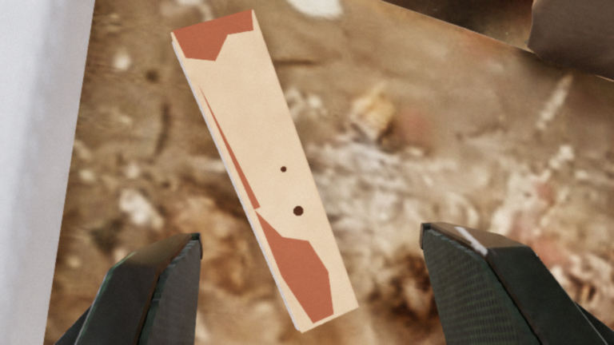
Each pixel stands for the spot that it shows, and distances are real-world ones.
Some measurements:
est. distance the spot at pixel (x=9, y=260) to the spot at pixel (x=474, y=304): 8 centimeters
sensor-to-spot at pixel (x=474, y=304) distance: 8 centimeters
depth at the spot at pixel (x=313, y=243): 12 centimeters
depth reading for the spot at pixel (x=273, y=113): 12 centimeters
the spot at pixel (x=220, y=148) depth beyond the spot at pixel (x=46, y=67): 2 centimeters
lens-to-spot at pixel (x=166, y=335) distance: 7 centimeters
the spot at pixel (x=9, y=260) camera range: 9 centimeters
